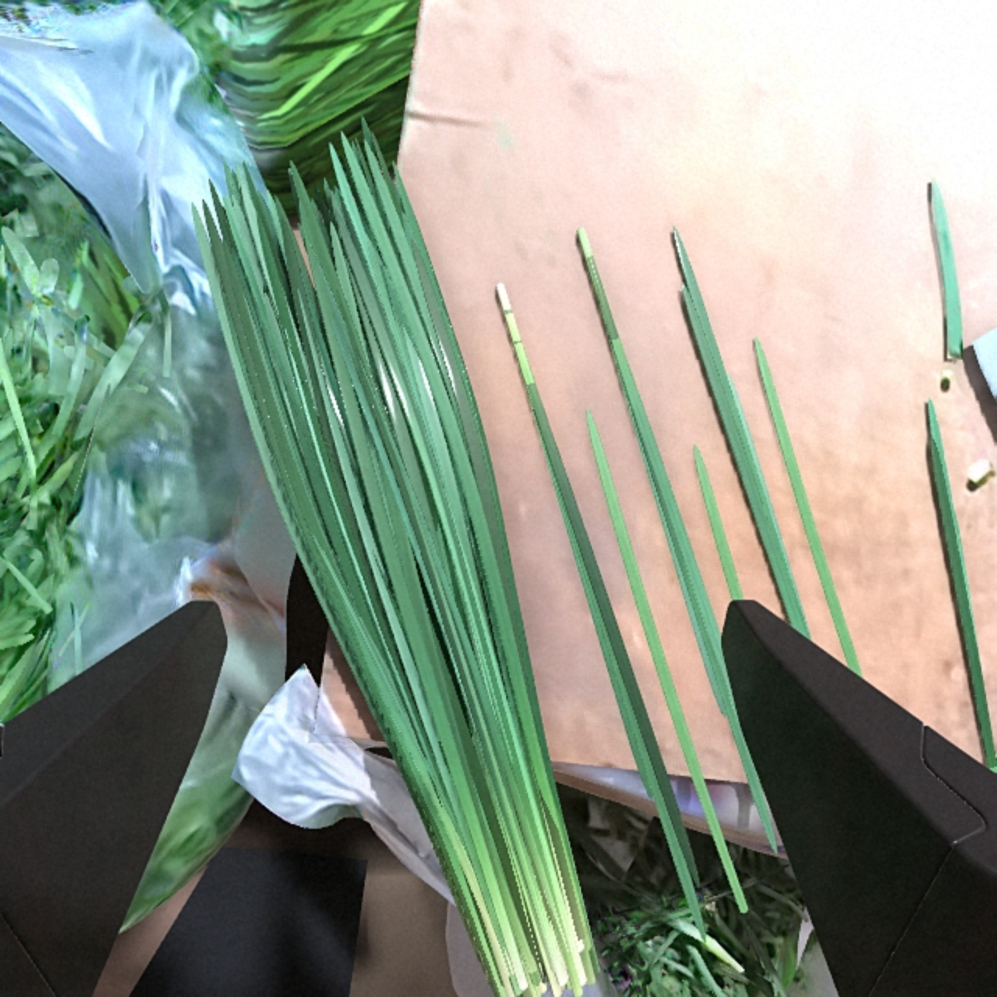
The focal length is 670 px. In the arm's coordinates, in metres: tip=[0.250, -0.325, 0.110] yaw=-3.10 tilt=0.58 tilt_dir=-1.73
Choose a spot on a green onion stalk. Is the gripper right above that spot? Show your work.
Green onion stalk: at (659, 479)
Going straight down, the gripper lands at: (440, 570)
Gap right in the image ≈ 0.101 m
Gap up in the image ≈ 0.039 m
Image right, in the arm's axes = (cos(yaw), sin(yaw)) = (cos(-3.10), sin(-3.10)) = (-0.999, -0.042)
Image up, in the arm's axes = (-sin(yaw), cos(yaw)) = (0.042, -0.999)
Move = gap right × image right + gap up × image up = 0.101 × (-0.999, -0.042) + 0.039 × (0.042, -0.999) = (-0.099, -0.043) m
Target = tip + move = (0.250, -0.325) + (-0.099, -0.043) = (0.151, -0.368) m
Distance to move = √((-0.099)² + (-0.043)²) = 0.108 m
Lined up (within 0.02 m)? 0.108 ≥ 0.02, so no
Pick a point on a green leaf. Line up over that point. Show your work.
Green leaf: at (614, 505)
Going straight down, the gripper lands at: (440, 570)
Gap right in the image ≈ 0.080 m
Gap up in the image ≈ 0.027 m
Image right, in the arm's axes = (cos(yaw), sin(yaw)) = (cos(-3.10), sin(-3.10)) = (-0.999, -0.042)
Image up, in the arm's axes = (-sin(yaw), cos(yaw)) = (0.042, -0.999)
Move = gap right × image right + gap up × image up = 0.080 × (-0.999, -0.042) + 0.027 × (0.042, -0.999) = (-0.079, -0.030) m
Target = tip + move = (0.250, -0.325) + (-0.079, -0.030) = (0.171, -0.355) m
Distance to move = √((-0.079)² + (-0.030)²) = 0.085 m
Lined up before the move (within 0.02 m)? 0.085 ≥ 0.02, so no
